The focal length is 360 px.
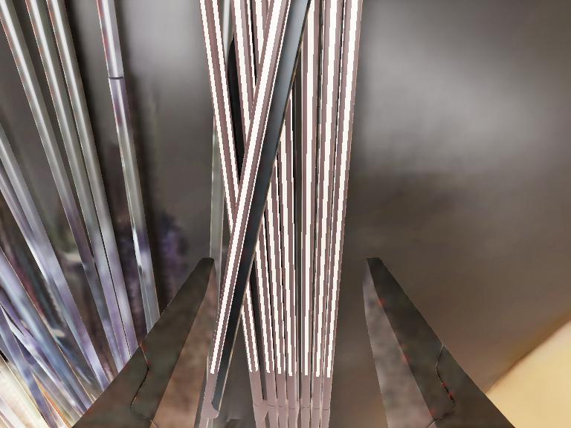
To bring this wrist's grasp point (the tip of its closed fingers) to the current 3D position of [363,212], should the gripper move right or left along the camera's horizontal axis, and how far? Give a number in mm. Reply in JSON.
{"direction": "right", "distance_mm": 24}

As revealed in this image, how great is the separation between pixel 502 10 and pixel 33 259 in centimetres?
15.8

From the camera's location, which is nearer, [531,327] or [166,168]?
[166,168]

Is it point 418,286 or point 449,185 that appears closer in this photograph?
point 449,185

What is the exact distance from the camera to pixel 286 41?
71 mm

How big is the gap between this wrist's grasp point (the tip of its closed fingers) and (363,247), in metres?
0.03

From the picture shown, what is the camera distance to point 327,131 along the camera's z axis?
0.09 meters

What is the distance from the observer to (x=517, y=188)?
0.11 meters

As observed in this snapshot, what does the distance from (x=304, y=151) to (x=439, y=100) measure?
0.04m

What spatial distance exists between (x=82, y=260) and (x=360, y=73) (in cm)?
10.2

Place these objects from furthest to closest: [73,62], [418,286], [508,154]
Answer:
[418,286], [508,154], [73,62]

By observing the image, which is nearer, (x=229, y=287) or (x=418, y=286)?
(x=229, y=287)

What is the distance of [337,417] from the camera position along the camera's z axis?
18.4 centimetres

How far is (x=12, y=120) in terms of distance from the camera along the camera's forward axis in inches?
3.76

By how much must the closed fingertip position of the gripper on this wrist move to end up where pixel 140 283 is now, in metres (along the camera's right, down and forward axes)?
(-0.051, 0.006, 0.002)

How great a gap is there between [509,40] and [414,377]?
0.09m

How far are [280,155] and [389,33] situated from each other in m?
0.04

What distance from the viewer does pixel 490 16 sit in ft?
0.29

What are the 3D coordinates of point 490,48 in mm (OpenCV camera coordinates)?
(52, -42, 93)

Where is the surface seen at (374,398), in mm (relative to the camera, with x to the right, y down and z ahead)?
(42, 87, 172)

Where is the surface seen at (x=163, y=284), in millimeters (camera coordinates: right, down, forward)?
(-43, 25, 129)

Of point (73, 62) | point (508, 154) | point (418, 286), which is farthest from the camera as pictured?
point (418, 286)

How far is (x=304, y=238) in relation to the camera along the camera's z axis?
0.11 m

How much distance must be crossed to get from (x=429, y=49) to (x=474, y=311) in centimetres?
9.9

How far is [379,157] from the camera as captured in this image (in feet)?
0.35

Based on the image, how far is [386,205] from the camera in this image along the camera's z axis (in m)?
0.12

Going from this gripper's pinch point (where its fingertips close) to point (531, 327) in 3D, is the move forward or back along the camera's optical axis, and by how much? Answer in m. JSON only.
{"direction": "forward", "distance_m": 0.028}
